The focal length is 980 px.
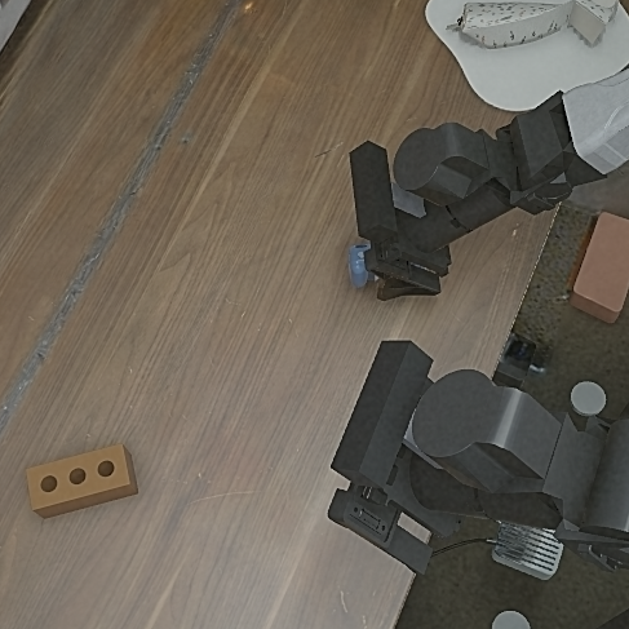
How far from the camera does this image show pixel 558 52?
120.5cm

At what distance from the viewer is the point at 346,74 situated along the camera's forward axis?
121.5 cm

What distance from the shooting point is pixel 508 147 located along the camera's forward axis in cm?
89.6

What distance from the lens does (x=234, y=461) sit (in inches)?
39.96

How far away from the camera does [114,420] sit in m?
1.04

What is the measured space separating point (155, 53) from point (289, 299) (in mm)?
390

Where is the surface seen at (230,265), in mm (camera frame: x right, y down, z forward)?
(-95, -56, 1112)

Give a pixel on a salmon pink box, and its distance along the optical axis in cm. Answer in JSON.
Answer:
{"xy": [615, 239], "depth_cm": 200.2}

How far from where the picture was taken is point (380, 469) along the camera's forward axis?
589mm

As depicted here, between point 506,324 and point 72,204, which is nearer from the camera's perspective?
point 506,324

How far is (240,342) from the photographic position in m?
1.07

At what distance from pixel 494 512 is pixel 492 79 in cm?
72.1

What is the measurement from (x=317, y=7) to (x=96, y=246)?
42.4 centimetres

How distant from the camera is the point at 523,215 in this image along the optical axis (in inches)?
43.98

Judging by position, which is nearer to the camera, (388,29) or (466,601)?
(388,29)

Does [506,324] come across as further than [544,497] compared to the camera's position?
Yes

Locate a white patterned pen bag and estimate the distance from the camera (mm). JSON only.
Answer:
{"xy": [543, 17], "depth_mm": 1178}

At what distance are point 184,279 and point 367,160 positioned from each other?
11.92 inches

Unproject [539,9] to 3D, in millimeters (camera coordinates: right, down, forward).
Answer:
(267, -363, 1175)
